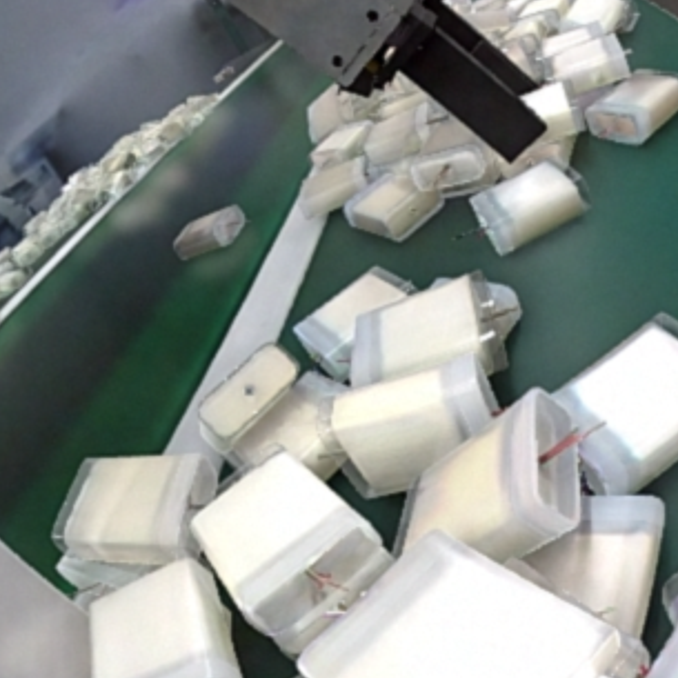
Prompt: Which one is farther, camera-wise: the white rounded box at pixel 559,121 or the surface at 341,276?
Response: The surface at 341,276 is further away.

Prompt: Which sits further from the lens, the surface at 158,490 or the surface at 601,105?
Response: I think the surface at 601,105.

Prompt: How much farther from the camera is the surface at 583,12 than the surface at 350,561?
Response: It's 21.2 centimetres deeper.

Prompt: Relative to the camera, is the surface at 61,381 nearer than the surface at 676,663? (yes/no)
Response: no

